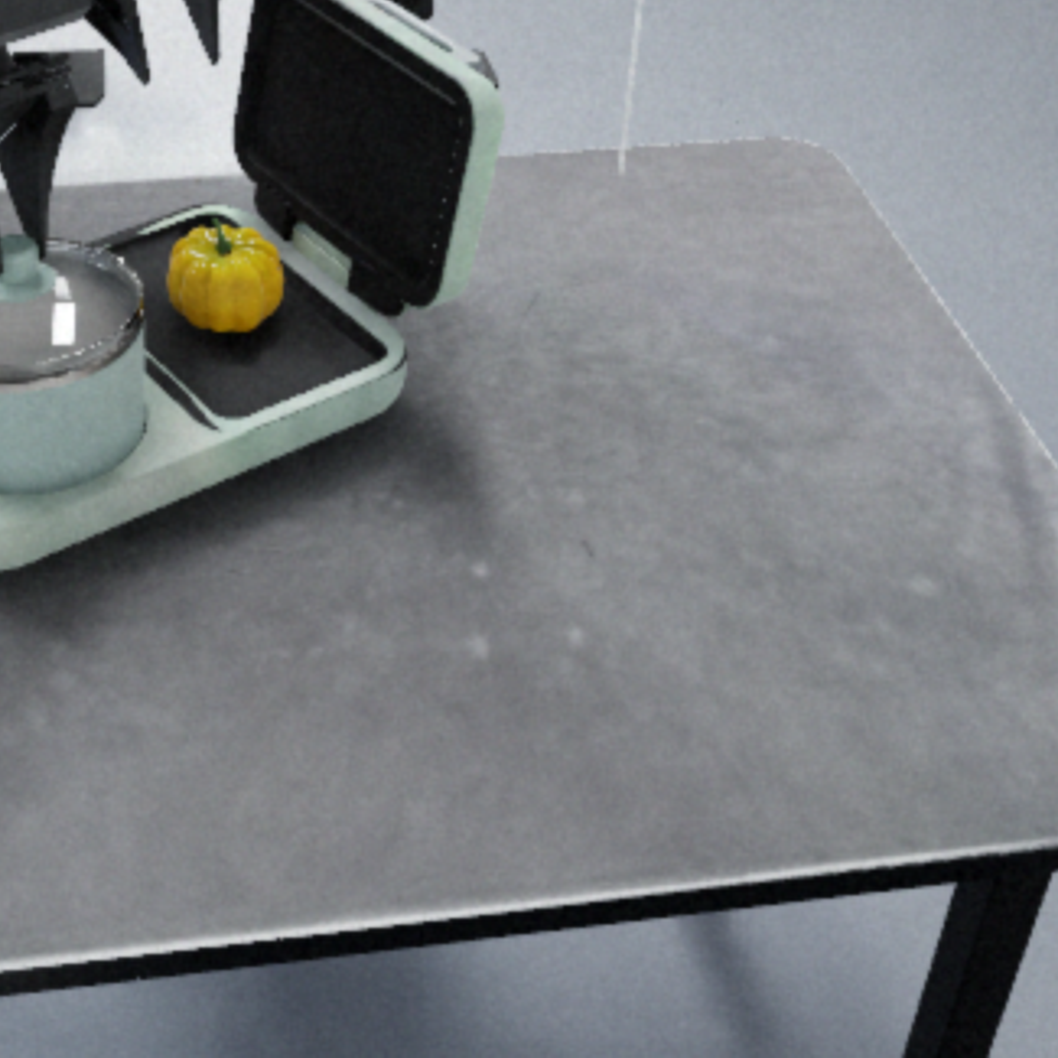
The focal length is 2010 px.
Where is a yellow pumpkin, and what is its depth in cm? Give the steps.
Location: (219, 291)
Opposite edges: (169, 265), (282, 288)
Span in the image = sqrt((282 - 169)**2 + (288 - 265)**2) = 115 px
Physical span ~ 8.1 cm
Depth = focal length * physical span / span in the image = 2010 * 8.1 / 115 = 141.6 cm
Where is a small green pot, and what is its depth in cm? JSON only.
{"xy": [96, 395], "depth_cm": 124.5}
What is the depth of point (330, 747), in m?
1.17
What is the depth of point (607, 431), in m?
1.42
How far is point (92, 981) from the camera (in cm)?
106.1
